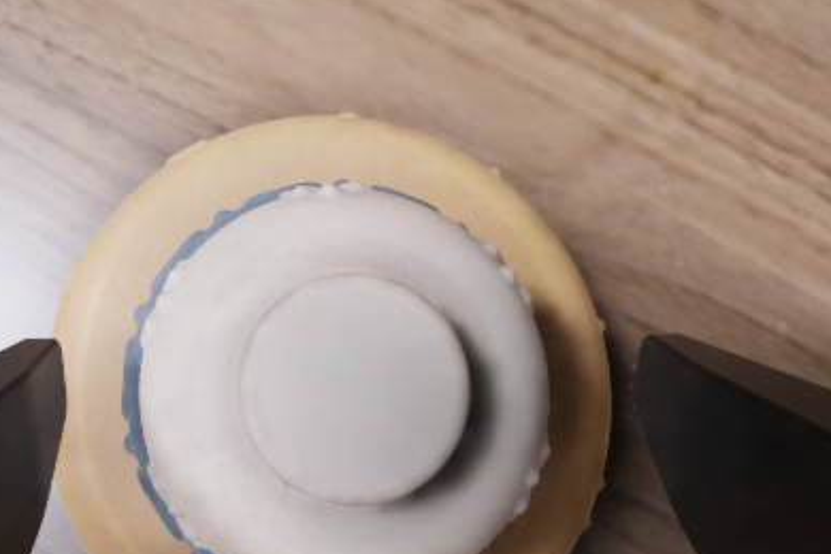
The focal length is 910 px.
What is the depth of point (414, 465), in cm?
9.8
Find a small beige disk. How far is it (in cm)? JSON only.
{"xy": [314, 320], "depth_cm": 10.0}
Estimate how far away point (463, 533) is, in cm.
10.6
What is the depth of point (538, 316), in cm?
14.6
